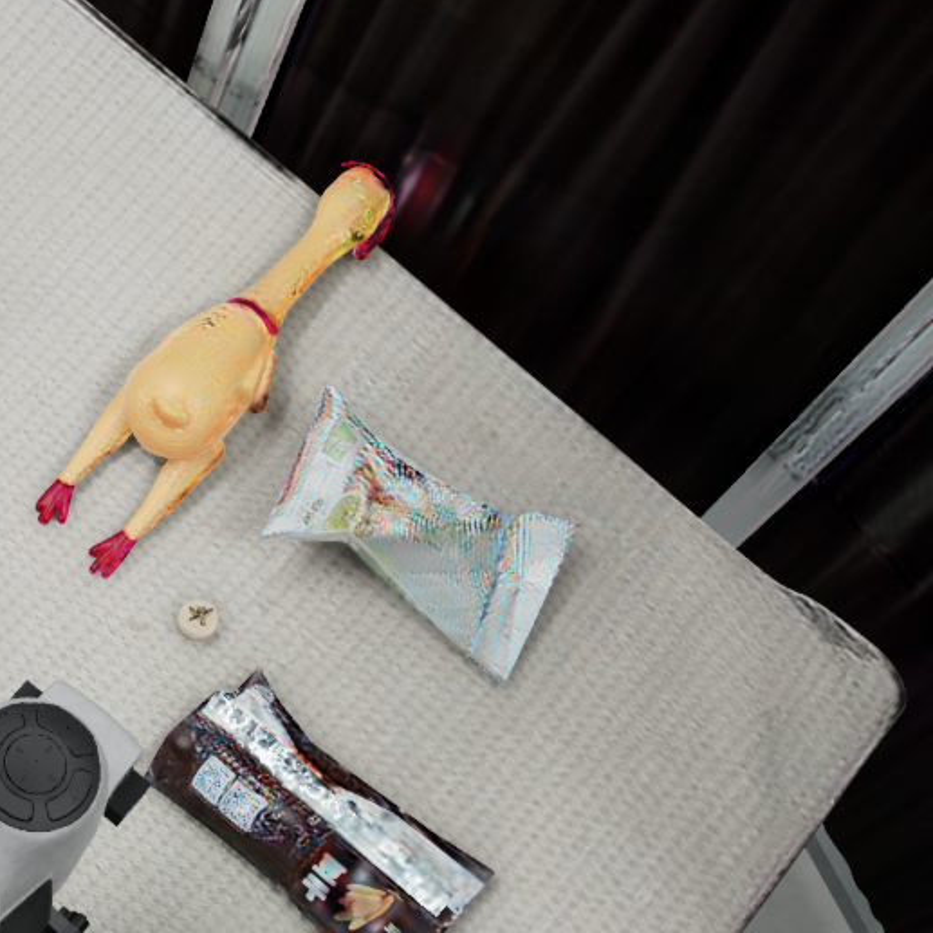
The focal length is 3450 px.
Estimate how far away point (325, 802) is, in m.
2.07
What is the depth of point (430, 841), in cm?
210.1
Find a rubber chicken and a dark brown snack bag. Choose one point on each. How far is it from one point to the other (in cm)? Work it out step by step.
Rubber chicken: at (204, 356), depth ≈ 213.0 cm
Dark brown snack bag: at (262, 762), depth ≈ 208.1 cm
Offset in the image plane ≈ 24.8 cm
Depth offset = 213.0 − 208.1 = 4.9 cm
Straight-line distance = √(offset in the image plane² + depth offset²) = √(24.8² + 4.9²) = 25.3 cm
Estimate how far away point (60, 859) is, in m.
1.74
